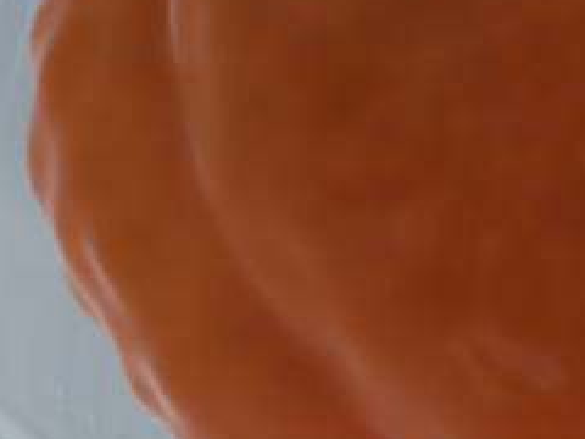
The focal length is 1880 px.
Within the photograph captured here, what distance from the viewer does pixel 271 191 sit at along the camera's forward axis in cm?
10.0

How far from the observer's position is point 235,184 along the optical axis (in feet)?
0.333

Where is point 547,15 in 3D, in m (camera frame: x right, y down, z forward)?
(0.013, -0.010, 0.094)

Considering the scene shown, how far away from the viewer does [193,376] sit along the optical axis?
11.1 centimetres

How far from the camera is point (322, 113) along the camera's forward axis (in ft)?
0.317

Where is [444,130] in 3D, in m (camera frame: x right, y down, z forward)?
(0.008, -0.004, 0.094)

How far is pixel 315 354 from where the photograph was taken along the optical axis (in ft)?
0.347

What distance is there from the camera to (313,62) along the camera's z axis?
0.314ft

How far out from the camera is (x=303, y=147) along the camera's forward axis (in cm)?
9.8

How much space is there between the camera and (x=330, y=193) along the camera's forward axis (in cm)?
9.7

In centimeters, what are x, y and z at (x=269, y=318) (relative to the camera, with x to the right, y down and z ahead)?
(-0.1, 0.6, 10.7)

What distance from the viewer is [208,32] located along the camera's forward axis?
0.100 metres

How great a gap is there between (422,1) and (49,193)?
0.032m
